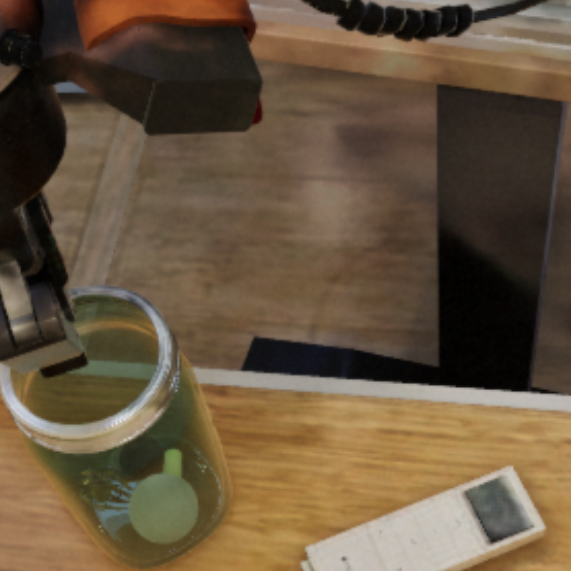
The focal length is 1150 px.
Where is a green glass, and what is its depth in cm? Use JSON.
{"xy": [172, 464], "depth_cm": 58.0}
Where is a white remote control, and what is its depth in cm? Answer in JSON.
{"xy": [380, 555], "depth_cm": 64.2}
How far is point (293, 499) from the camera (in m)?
0.683
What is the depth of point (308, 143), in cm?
180.7
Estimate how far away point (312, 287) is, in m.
1.664
